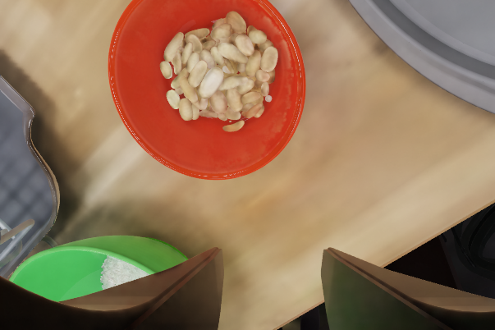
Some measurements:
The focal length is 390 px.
| the peanut near (176,41) lateral offset from jaws | Left by 6 centimetres. |
| tool tip to the peanut near (176,41) along axis | 15 centimetres. |
| tool tip to the spot at pixel (39,209) along axis | 14 centimetres. |
